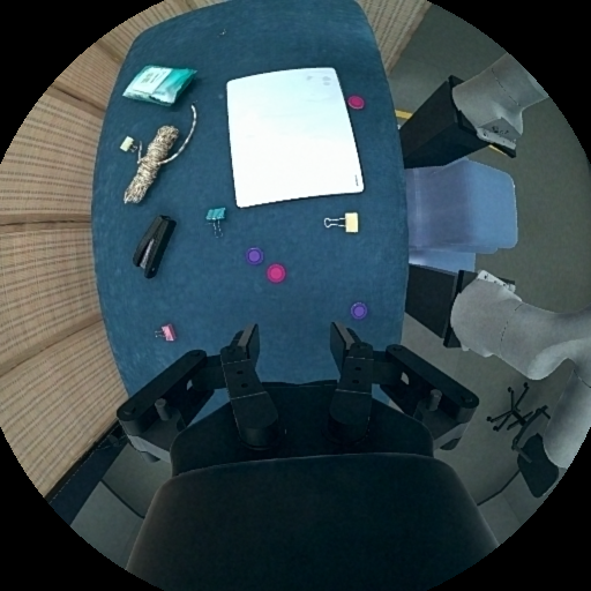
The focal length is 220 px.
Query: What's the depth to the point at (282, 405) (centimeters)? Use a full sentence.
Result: The distance between the lens and the point at (282, 405) is 7.0 cm.
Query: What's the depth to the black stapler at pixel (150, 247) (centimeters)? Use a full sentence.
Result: The distance between the lens and the black stapler at pixel (150, 247) is 35.5 cm.
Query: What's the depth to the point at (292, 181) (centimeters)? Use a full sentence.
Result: The distance between the lens and the point at (292, 181) is 34.5 cm.
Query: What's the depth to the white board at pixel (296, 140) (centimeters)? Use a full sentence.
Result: The distance between the lens and the white board at pixel (296, 140) is 32.6 cm.
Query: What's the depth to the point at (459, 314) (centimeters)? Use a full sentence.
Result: The distance between the lens and the point at (459, 314) is 36.2 cm.
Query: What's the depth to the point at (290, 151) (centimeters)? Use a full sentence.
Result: The distance between the lens and the point at (290, 151) is 33.2 cm.
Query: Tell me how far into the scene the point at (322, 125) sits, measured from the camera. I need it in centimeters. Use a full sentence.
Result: The camera sees the point at (322, 125) at a depth of 31.7 cm.
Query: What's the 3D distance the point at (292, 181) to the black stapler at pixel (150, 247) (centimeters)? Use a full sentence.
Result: The distance of the point at (292, 181) from the black stapler at pixel (150, 247) is about 28.9 cm.
